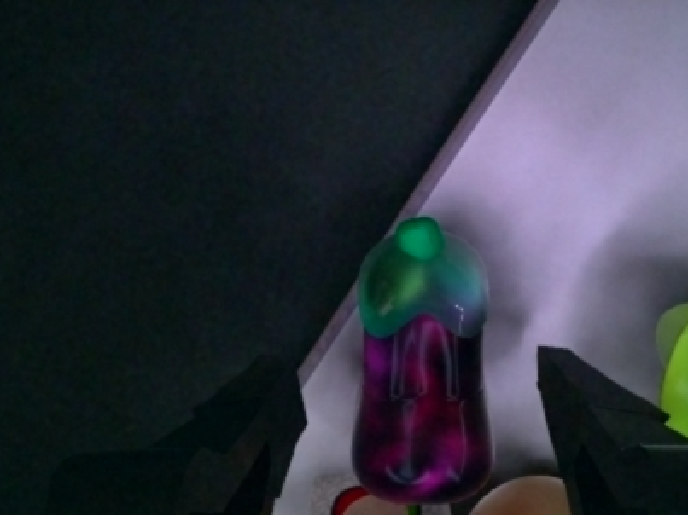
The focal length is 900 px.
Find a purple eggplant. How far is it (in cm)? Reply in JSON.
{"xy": [448, 452], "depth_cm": 20.6}
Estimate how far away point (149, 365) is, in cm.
24.4
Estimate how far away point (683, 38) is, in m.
0.185
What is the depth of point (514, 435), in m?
0.245
